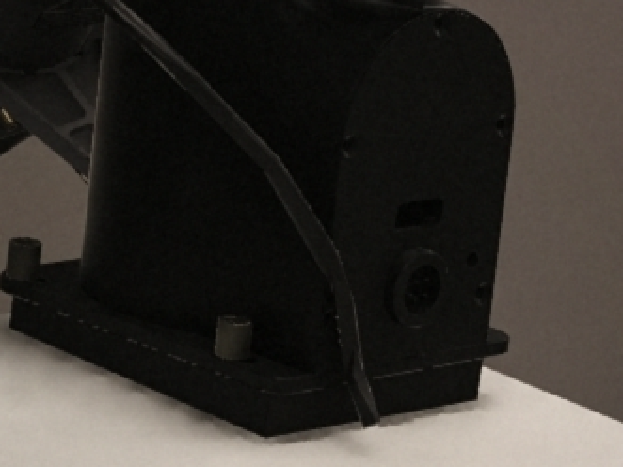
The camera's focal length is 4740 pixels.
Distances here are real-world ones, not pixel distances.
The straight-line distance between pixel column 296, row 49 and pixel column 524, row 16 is 121.6 cm.
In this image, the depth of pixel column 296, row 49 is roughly 105.1 cm.
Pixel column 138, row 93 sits 107.3 cm from the camera.
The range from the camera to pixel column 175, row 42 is 106.4 cm.
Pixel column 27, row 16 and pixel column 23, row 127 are 4.9 cm apart.
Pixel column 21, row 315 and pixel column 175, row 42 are 8.4 cm apart.
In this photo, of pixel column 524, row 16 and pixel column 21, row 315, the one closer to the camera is pixel column 21, row 315.
